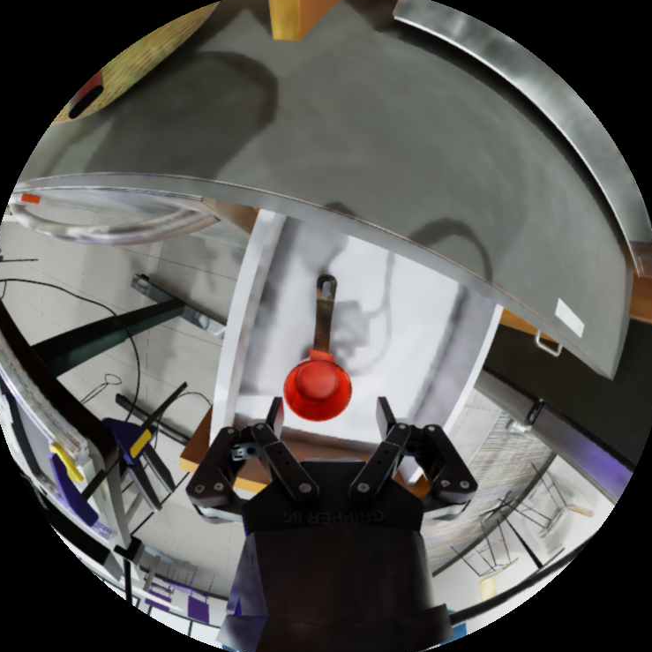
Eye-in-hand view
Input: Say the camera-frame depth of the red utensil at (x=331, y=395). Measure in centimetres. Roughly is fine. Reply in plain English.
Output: Relative to the camera, the red utensil at (x=331, y=395) sits at a depth of 24 cm.
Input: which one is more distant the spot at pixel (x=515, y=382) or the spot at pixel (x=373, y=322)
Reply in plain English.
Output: For the spot at pixel (x=515, y=382) versus the spot at pixel (x=373, y=322), the deeper object is the spot at pixel (x=515, y=382).
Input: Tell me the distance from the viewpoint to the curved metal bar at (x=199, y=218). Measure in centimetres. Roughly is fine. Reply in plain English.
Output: The curved metal bar at (x=199, y=218) lies at roughly 17 cm from the camera.
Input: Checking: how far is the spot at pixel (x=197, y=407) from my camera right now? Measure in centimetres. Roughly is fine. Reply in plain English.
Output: The spot at pixel (x=197, y=407) sits 102 cm from the camera.
